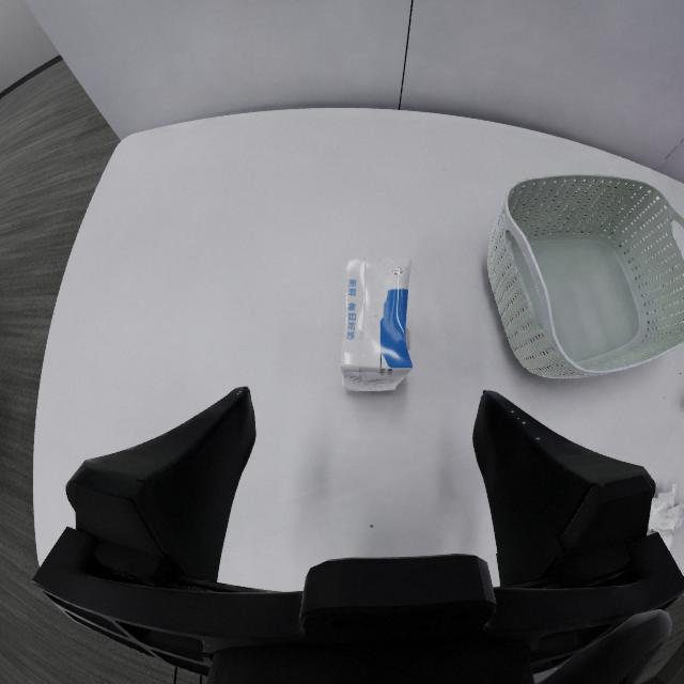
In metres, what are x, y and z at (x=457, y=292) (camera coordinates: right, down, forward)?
(0.101, -0.043, 0.289)

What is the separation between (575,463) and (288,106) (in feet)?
1.511

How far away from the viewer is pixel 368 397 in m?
0.272

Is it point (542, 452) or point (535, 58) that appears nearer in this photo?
point (542, 452)

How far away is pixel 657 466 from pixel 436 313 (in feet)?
0.957

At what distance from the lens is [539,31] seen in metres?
0.208

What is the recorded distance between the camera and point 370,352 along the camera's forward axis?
0.173 meters

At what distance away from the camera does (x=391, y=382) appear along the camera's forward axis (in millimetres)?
199

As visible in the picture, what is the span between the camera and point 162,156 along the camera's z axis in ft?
1.152

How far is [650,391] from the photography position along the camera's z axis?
0.255 metres

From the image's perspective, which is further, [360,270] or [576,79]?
[576,79]

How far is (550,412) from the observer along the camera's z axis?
26.0 centimetres

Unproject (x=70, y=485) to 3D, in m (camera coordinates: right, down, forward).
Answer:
(-0.056, 0.030, 0.052)

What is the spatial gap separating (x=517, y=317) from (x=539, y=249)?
11.8 cm

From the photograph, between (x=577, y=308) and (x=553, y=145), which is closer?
(x=577, y=308)

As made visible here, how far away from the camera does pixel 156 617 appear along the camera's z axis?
36mm

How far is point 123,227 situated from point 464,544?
0.465 m
